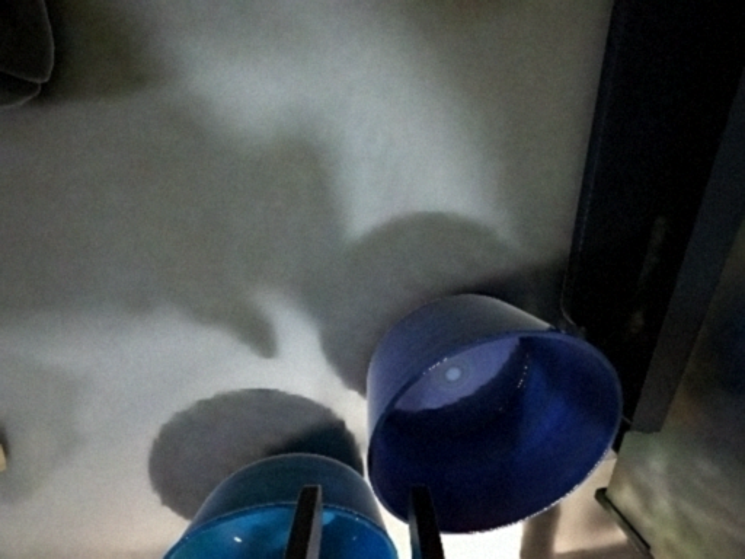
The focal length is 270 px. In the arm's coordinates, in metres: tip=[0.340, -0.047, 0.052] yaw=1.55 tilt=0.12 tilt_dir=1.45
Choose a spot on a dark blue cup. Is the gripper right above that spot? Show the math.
Dark blue cup: pixel (515, 428)
Going straight down, the gripper lands at: (357, 392)
Offset right in the picture ~ 0.090 m
Offset up in the picture ~ -0.021 m
Picture right, in the arm's axes = (cos(yaw), sin(yaw)) = (cos(1.55), sin(1.55)) = (0.021, 1.000)
Picture up, in the arm's axes = (-sin(yaw), cos(yaw)) = (-1.000, 0.021)
Move = offset right * picture right + offset up * picture up = 0.090 * (0.021, 1.000) + (-0.021) * (-1.000, 0.021) = (0.023, 0.090) m
Goal = tip + move = (0.340, -0.047) + (0.023, 0.090) = (0.363, 0.043) m
Distance to move = sqrt(0.023**2 + 0.090**2) = 0.093 m
Lined up (within 0.02 m)? 0.093 >= 0.02, so no
